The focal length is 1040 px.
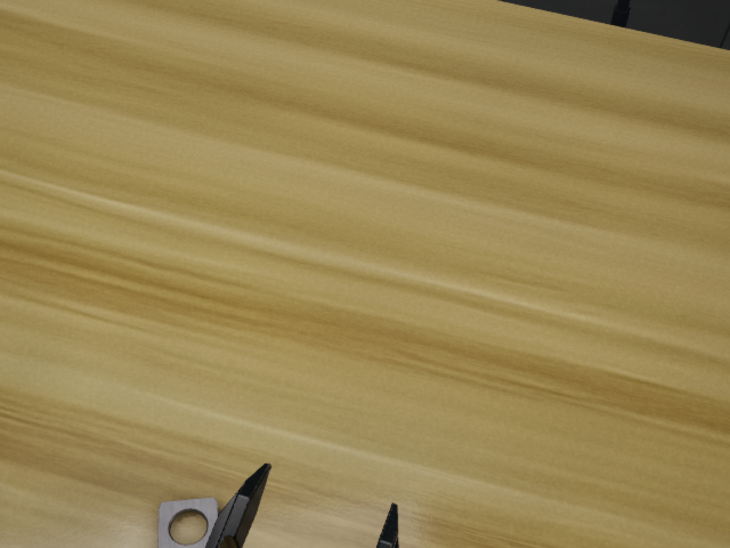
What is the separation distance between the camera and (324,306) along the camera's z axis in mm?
914

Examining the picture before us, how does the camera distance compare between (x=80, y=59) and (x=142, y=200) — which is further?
(x=80, y=59)

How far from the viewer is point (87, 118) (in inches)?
42.06

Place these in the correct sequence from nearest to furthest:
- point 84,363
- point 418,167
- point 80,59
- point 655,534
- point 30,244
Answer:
point 655,534 < point 84,363 < point 30,244 < point 418,167 < point 80,59

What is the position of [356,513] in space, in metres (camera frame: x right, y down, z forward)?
(-0.006, 0.180, 0.786)

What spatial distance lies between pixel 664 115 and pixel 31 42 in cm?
68.6

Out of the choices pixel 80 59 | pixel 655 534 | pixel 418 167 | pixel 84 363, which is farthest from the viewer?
pixel 80 59

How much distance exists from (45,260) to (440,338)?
0.36m

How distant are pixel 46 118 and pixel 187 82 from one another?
150mm

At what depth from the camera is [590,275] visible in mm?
940

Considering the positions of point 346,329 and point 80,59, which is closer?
point 346,329

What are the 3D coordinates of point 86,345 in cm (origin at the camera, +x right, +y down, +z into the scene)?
(-23.6, 6.0, 88.4)

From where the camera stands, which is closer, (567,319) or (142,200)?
(567,319)

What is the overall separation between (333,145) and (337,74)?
110 mm

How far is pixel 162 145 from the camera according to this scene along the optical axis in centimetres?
104.3

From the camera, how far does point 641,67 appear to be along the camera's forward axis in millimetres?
1131

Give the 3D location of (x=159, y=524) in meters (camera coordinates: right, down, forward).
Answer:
(-0.152, 0.185, 0.773)

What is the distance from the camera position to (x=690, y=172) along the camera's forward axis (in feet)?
3.37

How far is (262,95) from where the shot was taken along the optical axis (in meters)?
1.09

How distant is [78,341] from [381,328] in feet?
0.85

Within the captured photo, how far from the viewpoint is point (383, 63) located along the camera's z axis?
1131 mm

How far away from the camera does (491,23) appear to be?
46.41 inches

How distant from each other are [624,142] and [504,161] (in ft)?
0.42
